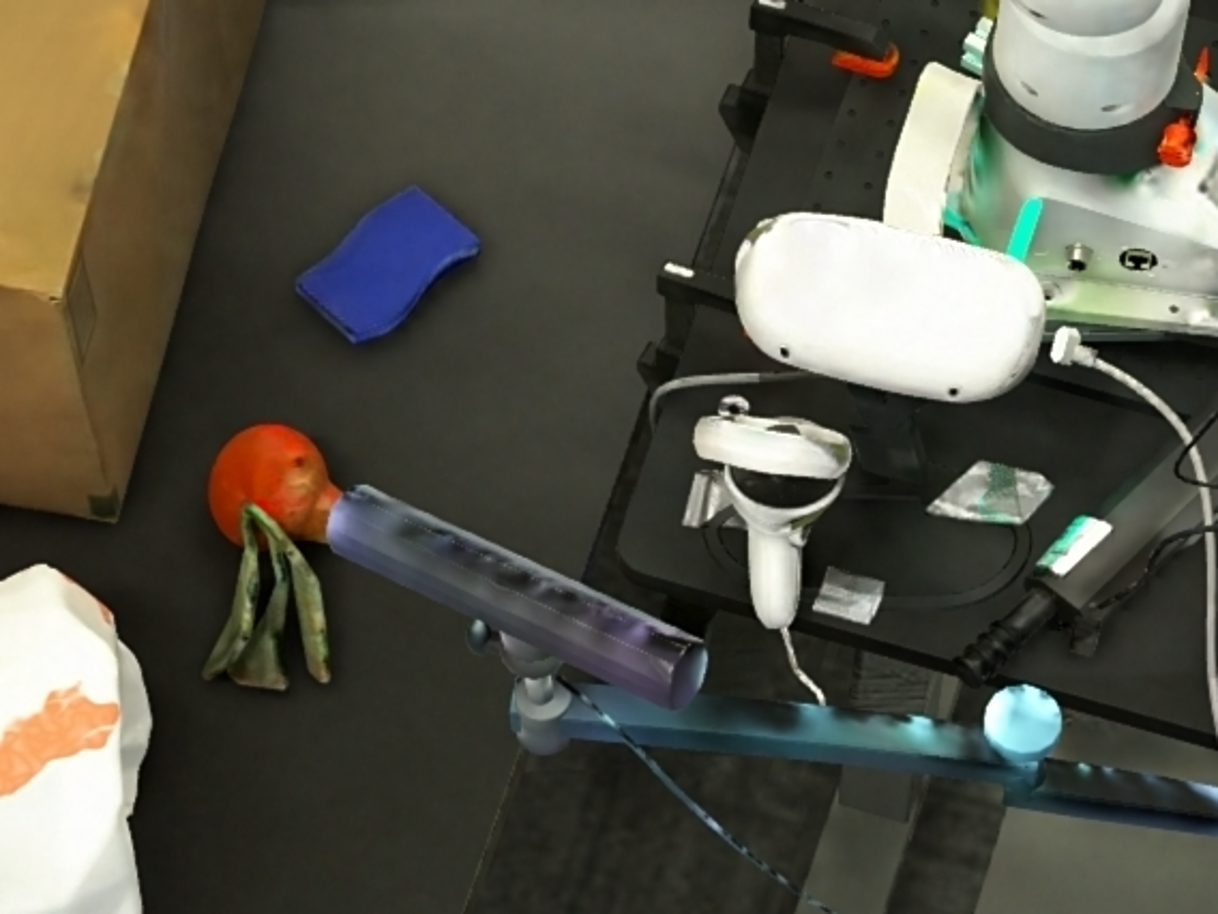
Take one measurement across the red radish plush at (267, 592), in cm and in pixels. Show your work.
Actual size ~ 17.1 cm
Edge pixels: (261, 686), (279, 425)
Apparent size = sqrt((279 - 261)**2 + (686 - 425)**2) = 262 px
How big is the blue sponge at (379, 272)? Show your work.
Actual size ~ 11.7 cm
Edge pixels: (327, 319), (448, 212)
Apparent size = sqrt((448 - 327)**2 + (319 - 212)**2) = 162 px
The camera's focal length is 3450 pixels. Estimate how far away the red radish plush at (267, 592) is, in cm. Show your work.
Distance from the camera = focal length * actual size / apparent size = 3450 * 17.1 / 262 = 225.2 cm
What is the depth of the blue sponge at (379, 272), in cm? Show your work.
Distance from the camera = focal length * actual size / apparent size = 3450 * 11.7 / 162 = 249.2 cm
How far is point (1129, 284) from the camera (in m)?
2.133
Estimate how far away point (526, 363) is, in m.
2.342
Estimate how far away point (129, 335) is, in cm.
223.4
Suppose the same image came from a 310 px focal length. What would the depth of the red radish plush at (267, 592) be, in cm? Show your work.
Distance from the camera = focal length * actual size / apparent size = 310 * 17.1 / 262 = 20.2 cm
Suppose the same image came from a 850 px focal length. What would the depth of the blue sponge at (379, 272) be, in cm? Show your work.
Distance from the camera = focal length * actual size / apparent size = 850 * 11.7 / 162 = 61.4 cm
